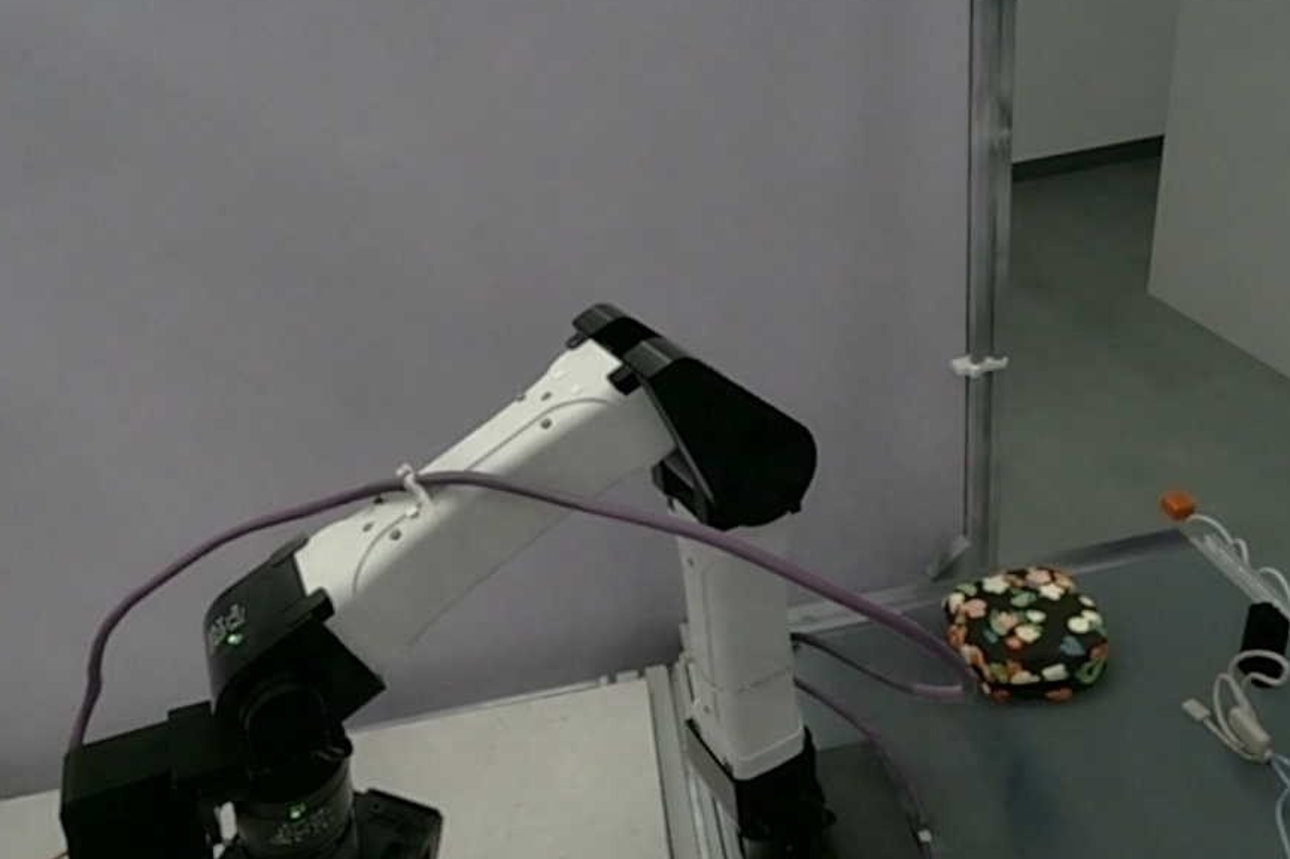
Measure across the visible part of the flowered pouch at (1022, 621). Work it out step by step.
Actual span ~ 12.6 cm
Endpoints: (1004, 571), (1051, 700)
Apparent span = sqrt((1051 - 1004)**2 + (700 - 571)**2) = 137 px
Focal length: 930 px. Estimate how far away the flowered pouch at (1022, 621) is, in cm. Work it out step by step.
Depth = focal length * actual span / apparent span = 930 * 12.6 / 137 = 85.5 cm
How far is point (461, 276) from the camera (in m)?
0.77
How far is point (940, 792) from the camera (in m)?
0.75
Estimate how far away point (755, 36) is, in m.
0.71
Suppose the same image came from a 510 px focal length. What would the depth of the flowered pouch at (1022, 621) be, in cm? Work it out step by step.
Depth = focal length * actual span / apparent span = 510 * 12.6 / 137 = 46.9 cm
